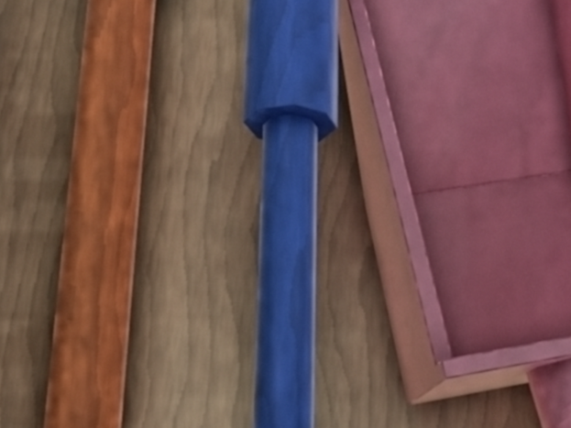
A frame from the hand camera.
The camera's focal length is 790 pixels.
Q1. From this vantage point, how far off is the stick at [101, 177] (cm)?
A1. The camera is 14.7 centimetres from the stick at [101, 177].

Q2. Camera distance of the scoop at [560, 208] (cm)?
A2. Looks like 16.0 centimetres.

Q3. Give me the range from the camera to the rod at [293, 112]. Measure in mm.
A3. 124 millimetres.

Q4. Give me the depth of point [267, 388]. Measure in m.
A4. 0.111 metres from the camera.

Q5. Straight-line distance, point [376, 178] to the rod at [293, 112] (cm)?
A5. My estimate is 2.9 centimetres.

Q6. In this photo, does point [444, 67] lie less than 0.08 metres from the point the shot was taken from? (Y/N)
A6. N

